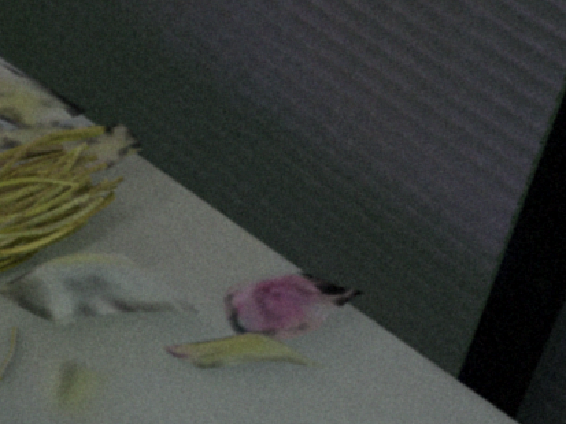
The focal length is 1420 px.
Could you estimate how far the spot at (x=71, y=200) is from the camera?
(1) 0.72 meters
(2) 1.23 meters
(3) 0.42 meters
(4) 2.12 meters
2
Tell me how far into the scene the spot at (x=52, y=151) sits, measured from the camera.
(1) 0.87 meters
(2) 1.28 meters
2
Between the spot at (x=52, y=151) and the spot at (x=71, y=200), what's the distance?
(1) 0.07 meters
(2) 0.14 meters
1
What distance is the spot at (x=45, y=179) from the camera at?
(1) 0.84 meters
(2) 1.21 meters
2
Between the spot at (x=544, y=240) and the spot at (x=45, y=179), how far is it?
(1) 0.14 meters
(2) 0.42 meters
(3) 0.73 meters
(4) 0.25 meters
2
